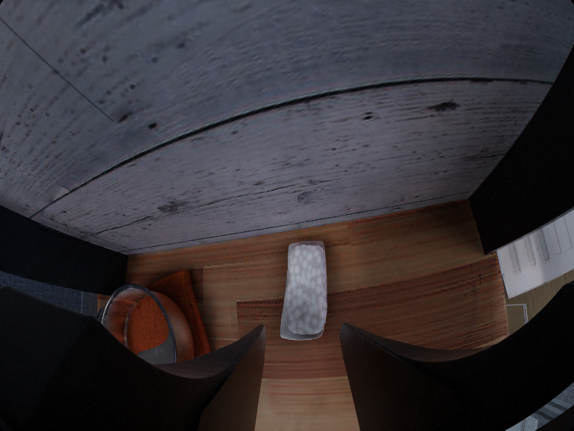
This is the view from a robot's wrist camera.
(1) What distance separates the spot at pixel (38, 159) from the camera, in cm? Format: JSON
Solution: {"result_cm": 6.8}
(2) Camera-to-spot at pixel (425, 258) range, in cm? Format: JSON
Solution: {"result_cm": 15.1}
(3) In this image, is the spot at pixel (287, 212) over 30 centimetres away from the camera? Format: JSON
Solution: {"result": false}
